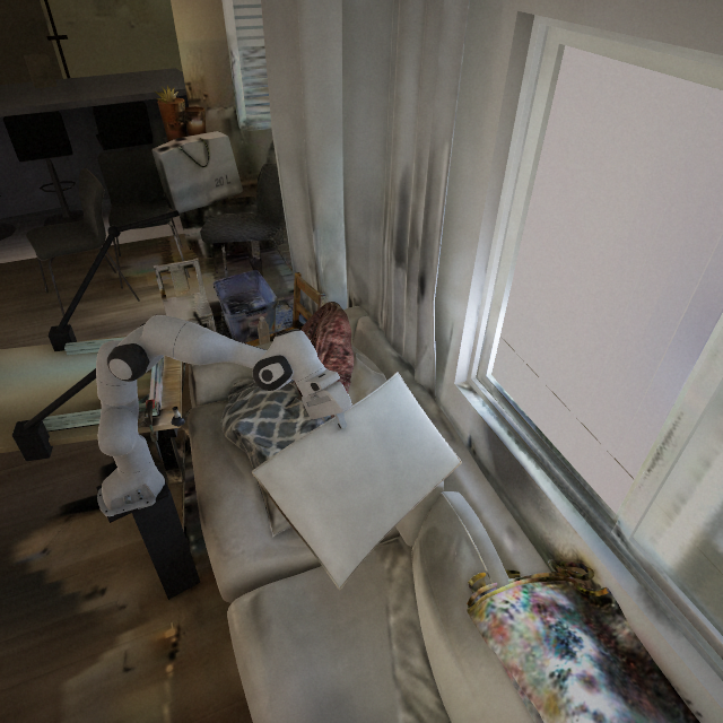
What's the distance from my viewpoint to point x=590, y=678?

Approx. 1.33 m

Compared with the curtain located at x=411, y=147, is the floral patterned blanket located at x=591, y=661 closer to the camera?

Yes

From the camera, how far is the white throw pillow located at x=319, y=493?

Approx. 1.34 m

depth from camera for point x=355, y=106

Approx. 2.11 m

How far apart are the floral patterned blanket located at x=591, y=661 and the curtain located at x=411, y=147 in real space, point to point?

Approx. 1.65 m

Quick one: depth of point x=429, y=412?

Approx. 2.17 m

